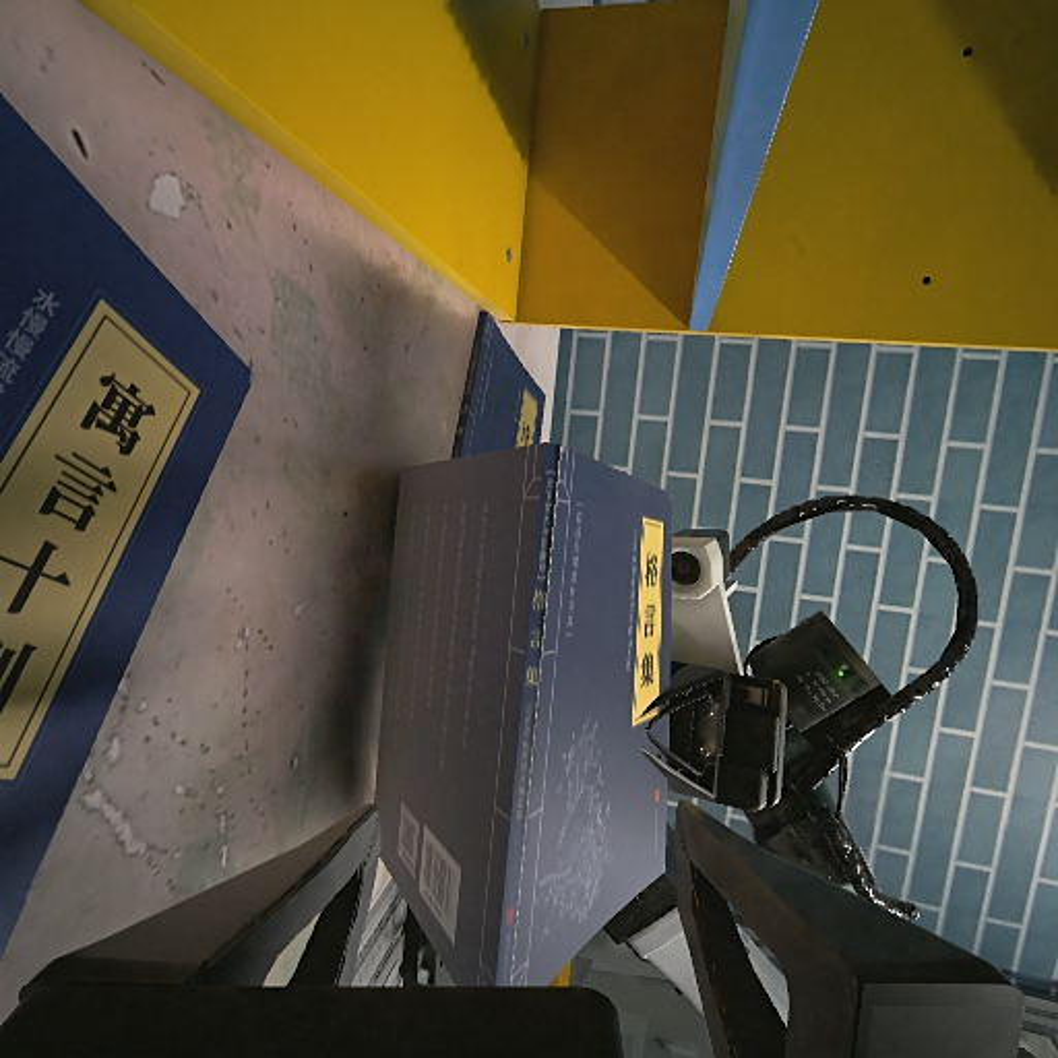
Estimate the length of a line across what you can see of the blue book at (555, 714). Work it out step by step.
Physical size: about 12.9 cm
Edge pixels: (380, 710), (652, 717)
Apparent size = sqrt((652 - 380)^2 + (717 - 710)^2) = 272 px
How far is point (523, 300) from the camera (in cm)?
43.1
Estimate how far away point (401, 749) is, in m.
0.27
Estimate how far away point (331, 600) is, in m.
0.25
